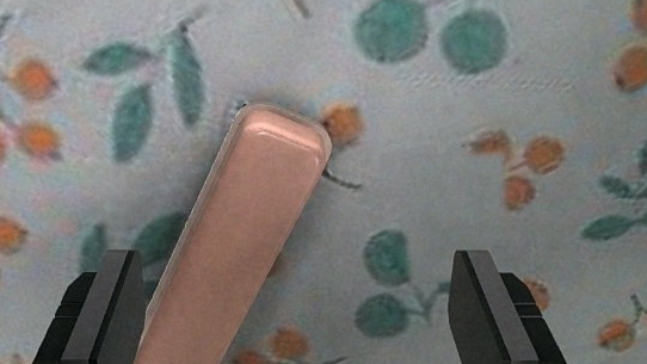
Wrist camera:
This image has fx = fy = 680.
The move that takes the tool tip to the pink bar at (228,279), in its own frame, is 0.031 m to the left, 0.109 m down and 0.138 m forward.
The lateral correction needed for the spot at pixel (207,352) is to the left.
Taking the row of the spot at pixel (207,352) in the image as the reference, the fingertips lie above it.
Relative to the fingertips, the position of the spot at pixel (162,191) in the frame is higher.
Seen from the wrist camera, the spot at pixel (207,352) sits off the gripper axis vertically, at 0.155 m down.
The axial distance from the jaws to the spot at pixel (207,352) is 0.137 m.
